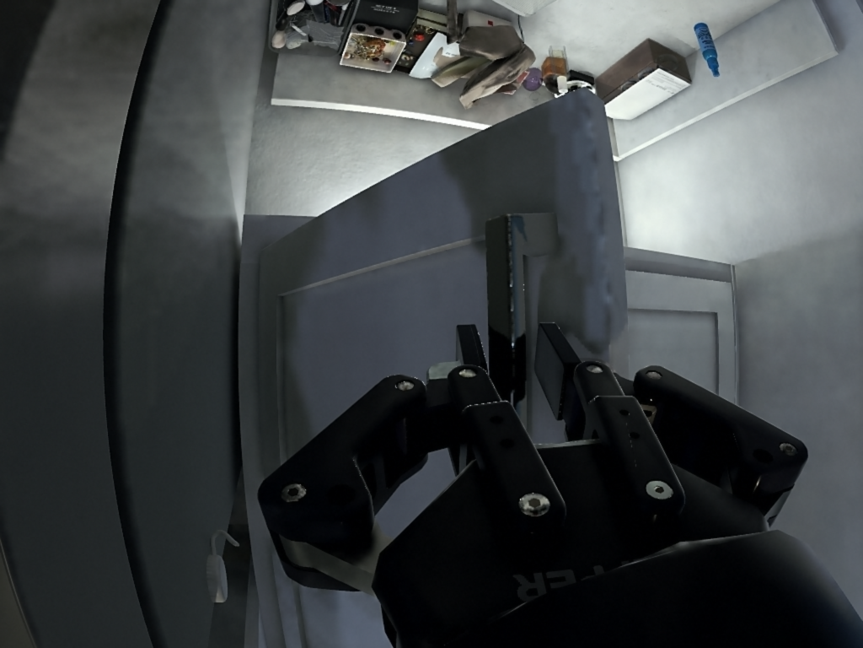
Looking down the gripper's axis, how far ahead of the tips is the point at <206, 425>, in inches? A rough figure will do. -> roughly 3 in
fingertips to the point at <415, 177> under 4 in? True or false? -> false
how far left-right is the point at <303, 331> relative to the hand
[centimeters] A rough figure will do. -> 13 cm left
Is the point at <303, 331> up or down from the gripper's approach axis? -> down
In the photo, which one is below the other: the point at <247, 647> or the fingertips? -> the point at <247, 647>
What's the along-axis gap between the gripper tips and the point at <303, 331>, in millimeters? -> roughly 191 mm
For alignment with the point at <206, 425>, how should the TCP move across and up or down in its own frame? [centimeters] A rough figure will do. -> 19 cm left / 10 cm down
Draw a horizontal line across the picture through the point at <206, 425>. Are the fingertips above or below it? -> above
